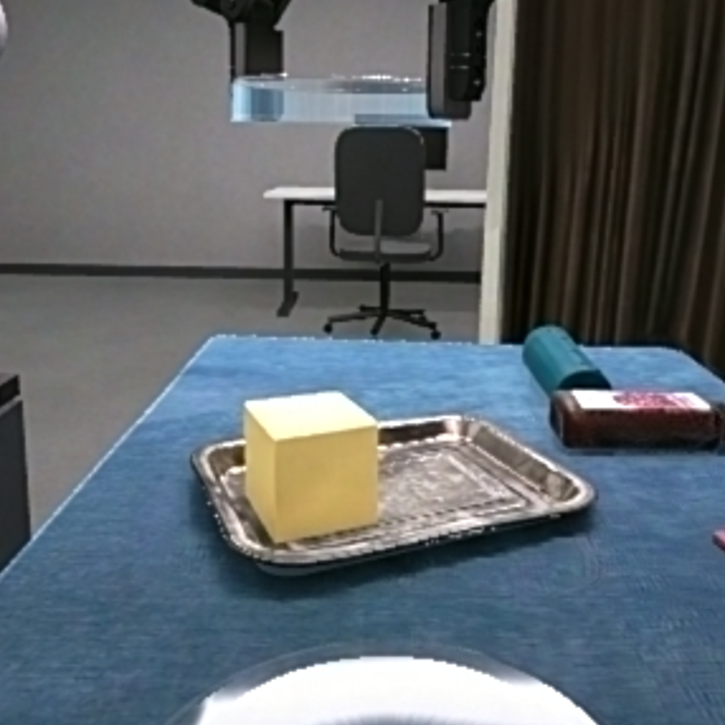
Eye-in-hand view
The actual distance between the silver rectangular tray seen at [490, 482] and the surface at [125, 444] is close to 29.7 centimeters.
From the viewpoint of this photo, the silver rectangular tray seen at [490, 482] is 56.3 centimeters away.
In the real scene, the yellow cube seen at [335, 462] and the teal cylinder seen at [579, 373] are separated by 31.7 centimeters, point to point.
